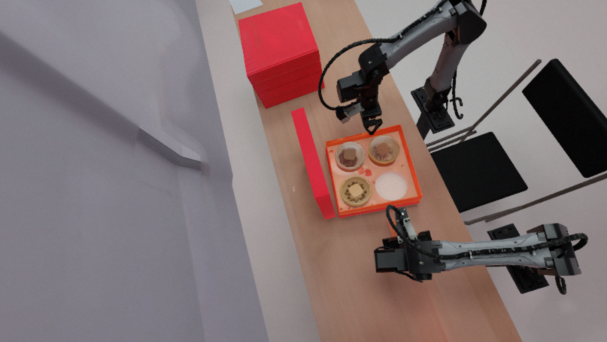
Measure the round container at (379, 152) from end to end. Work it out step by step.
Physical size ≈ 11.2 cm
Opposite edges: (367, 149), (399, 149)
Size in the image = 399 − 367 = 32 px
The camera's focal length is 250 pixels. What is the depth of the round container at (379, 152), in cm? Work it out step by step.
Depth = focal length × physical size / size in the image = 250 × 11.2 / 32 = 87.5 cm
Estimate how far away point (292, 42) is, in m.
0.972
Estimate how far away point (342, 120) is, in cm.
89.5
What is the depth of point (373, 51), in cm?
69.3
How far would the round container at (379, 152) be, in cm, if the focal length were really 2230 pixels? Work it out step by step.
Depth = focal length × physical size / size in the image = 2230 × 11.2 / 32 = 780.5 cm
